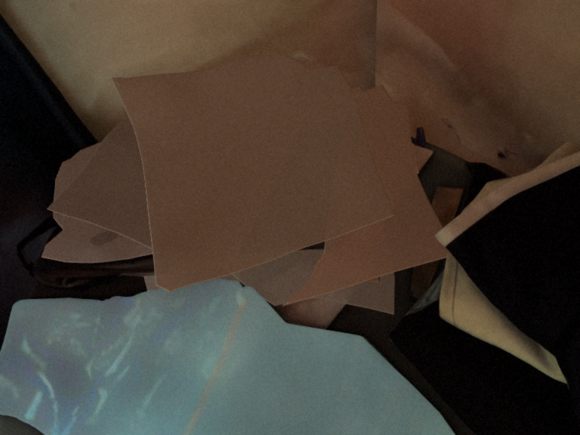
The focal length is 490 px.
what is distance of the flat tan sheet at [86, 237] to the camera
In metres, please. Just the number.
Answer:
0.599
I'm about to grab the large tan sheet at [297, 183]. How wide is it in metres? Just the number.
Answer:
0.283
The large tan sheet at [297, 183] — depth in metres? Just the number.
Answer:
0.587
